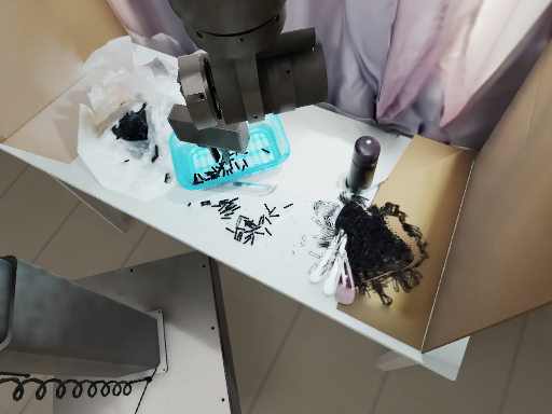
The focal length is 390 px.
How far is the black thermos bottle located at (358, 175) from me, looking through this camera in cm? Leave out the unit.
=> 89
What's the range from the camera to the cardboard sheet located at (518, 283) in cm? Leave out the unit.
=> 44
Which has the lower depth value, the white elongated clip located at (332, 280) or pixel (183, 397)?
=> white elongated clip located at (332, 280)
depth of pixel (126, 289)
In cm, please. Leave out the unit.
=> 126
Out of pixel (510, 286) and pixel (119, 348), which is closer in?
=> pixel (510, 286)
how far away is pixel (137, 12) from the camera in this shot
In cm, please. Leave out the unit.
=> 119
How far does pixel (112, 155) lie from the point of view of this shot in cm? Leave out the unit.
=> 107
